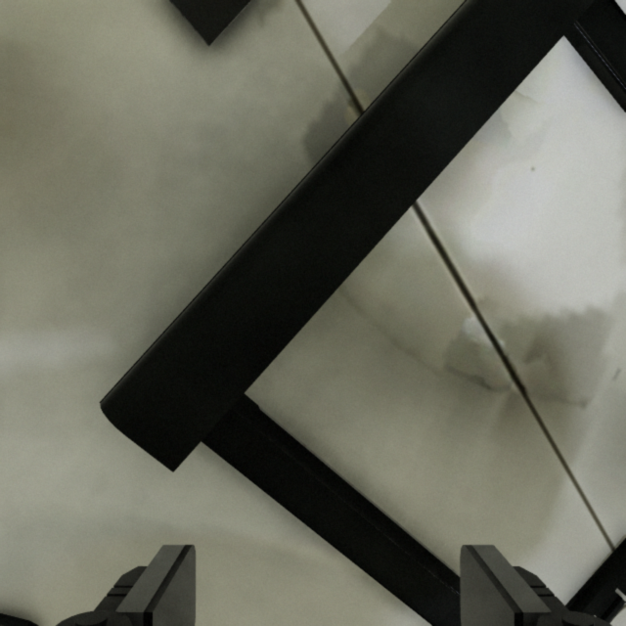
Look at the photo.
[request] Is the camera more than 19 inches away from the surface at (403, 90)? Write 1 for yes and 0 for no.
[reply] 0
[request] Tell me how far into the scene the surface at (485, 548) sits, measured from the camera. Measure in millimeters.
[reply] 137 millimeters
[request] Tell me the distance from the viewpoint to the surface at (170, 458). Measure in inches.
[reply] 7.5 inches
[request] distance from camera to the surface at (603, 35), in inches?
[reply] 10.7 inches
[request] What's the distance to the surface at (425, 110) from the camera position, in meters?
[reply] 0.196 meters
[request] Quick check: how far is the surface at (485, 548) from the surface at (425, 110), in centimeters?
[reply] 13.1 centimeters
